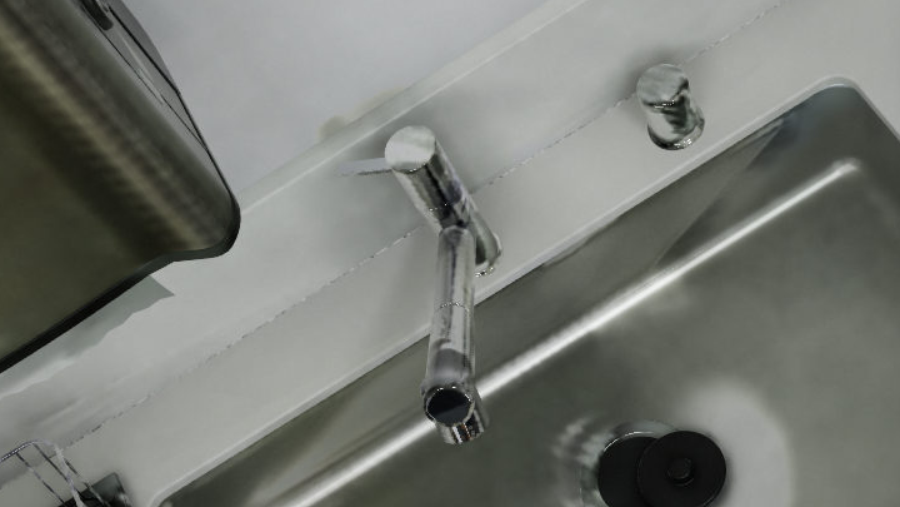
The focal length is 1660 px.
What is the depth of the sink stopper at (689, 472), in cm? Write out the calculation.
True size ≈ 7.8 cm
Endpoints: (638, 472), (725, 472)
Size in pixels = 725 - 638 = 87 px
Distance = focal length × true size / size in pixels = 1660 × 7.8 / 87 = 148.8 cm
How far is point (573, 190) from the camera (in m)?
1.482
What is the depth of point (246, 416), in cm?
146.9
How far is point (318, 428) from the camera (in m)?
1.504
